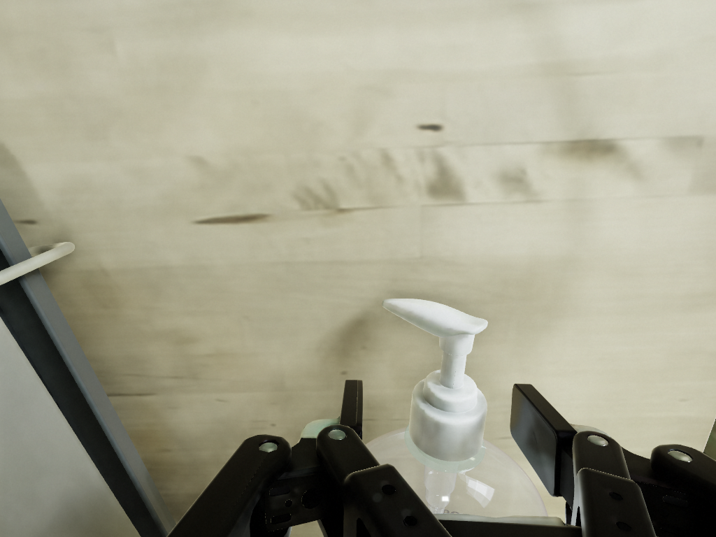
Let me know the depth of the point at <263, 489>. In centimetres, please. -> 9.5 cm
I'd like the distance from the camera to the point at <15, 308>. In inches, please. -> 6.1 in
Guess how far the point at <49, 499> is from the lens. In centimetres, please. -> 12.5 cm
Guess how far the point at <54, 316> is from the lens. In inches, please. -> 6.0 in
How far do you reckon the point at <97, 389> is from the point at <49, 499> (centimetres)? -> 4.8 cm
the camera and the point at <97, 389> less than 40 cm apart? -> Yes
